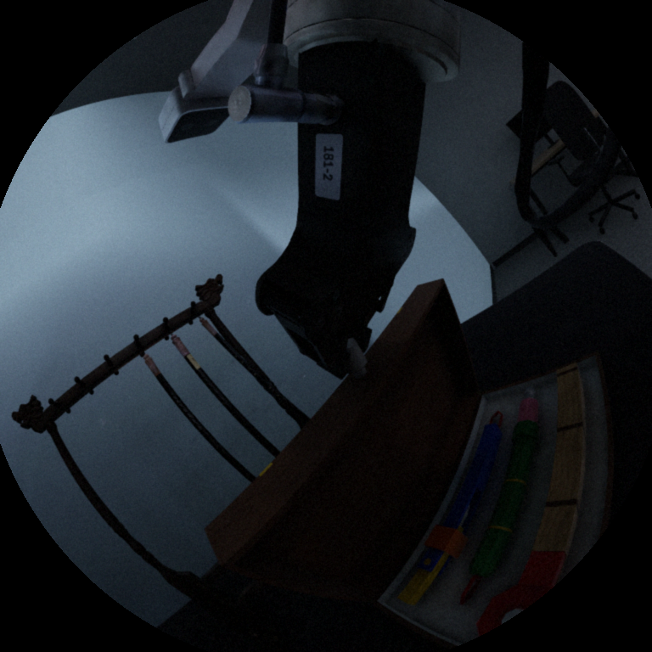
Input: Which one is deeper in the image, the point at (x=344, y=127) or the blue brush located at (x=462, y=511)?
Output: The blue brush located at (x=462, y=511), by depth.
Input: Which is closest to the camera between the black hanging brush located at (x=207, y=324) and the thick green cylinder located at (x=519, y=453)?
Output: The thick green cylinder sits closer.
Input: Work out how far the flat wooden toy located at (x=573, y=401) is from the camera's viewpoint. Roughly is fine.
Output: Around 11 cm.
